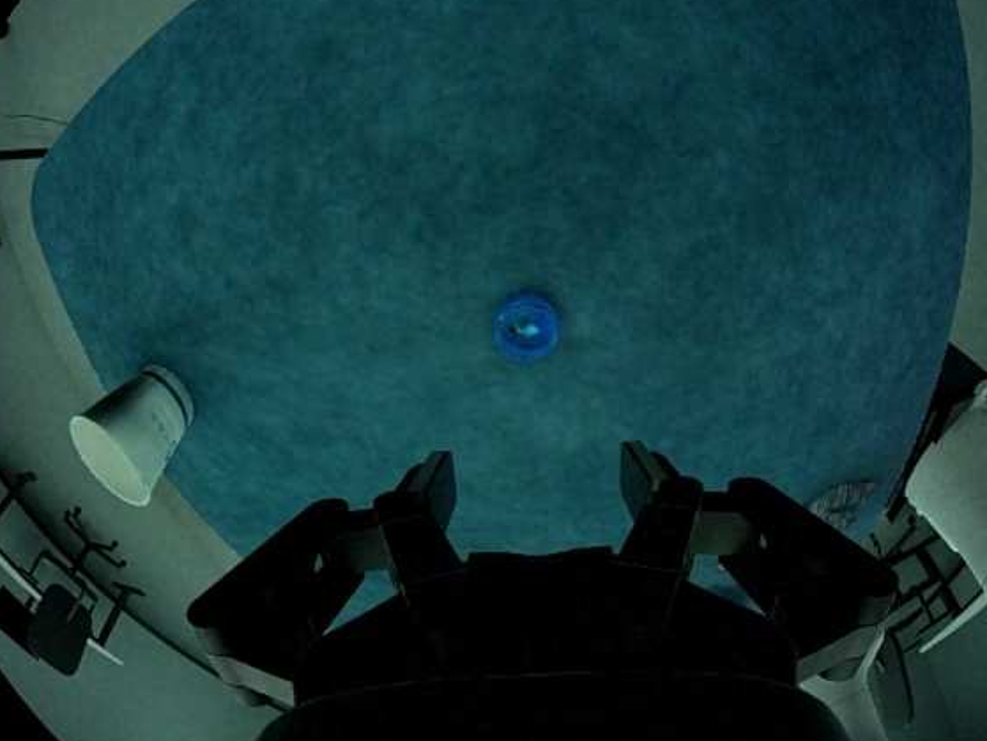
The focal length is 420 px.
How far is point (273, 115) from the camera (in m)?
0.15
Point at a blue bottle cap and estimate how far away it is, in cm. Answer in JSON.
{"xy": [524, 336], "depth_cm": 21.1}
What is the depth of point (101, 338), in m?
0.21
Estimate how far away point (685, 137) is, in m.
0.16
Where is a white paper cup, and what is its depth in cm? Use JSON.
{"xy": [144, 404], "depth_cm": 19.0}
